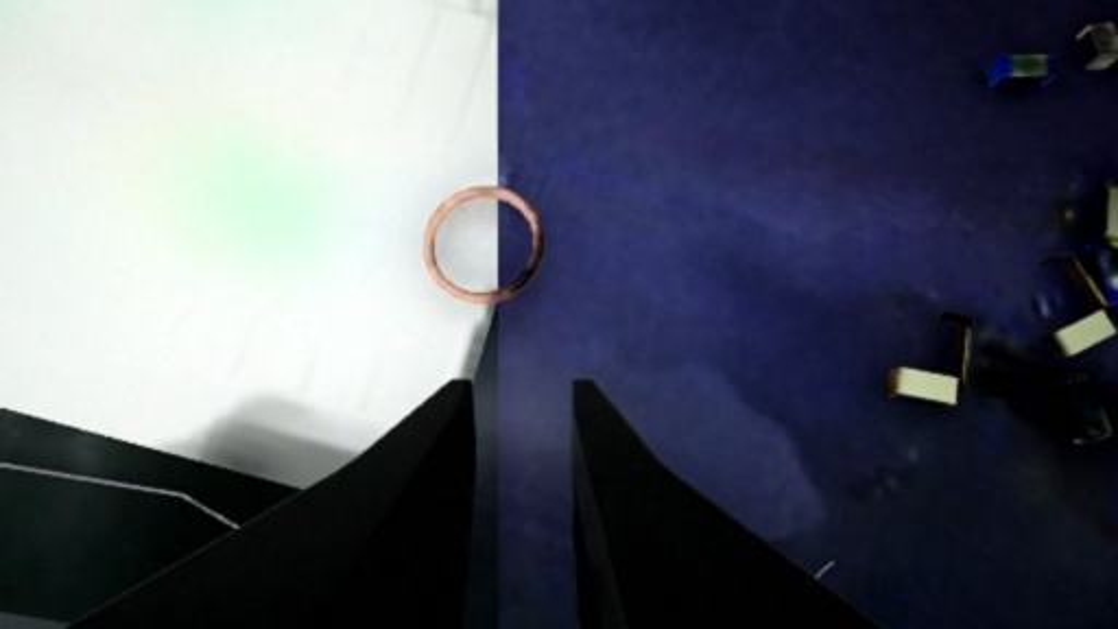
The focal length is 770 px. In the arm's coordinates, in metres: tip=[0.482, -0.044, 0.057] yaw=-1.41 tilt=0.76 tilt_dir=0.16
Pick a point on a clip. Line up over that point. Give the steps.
Clip: pixel (1042, 70)
Spot straight below the gripper: (530, 434)
Offset right in the image ≈ 0.103 m
Offset up in the image ≈ 0.072 m
Image right, in the arm's axes = (cos(yaw), sin(yaw)) = (cos(-1.41), sin(-1.41)) = (0.160, -0.987)
Image up, in the arm's axes = (-sin(yaw), cos(yaw)) = (0.987, 0.160)
Move = offset right × image right + offset up × image up = 0.103 × (0.160, -0.987) + 0.072 × (0.987, 0.160) = (0.088, -0.090) m
New position = tip + move = (0.482, -0.044) + (0.088, -0.090) = (0.570, -0.134) m
Length of the move = √(0.088² + (-0.090)²) = 0.126 m
Lined up already (within 0.02 m)? 0.126 ≥ 0.02, so no
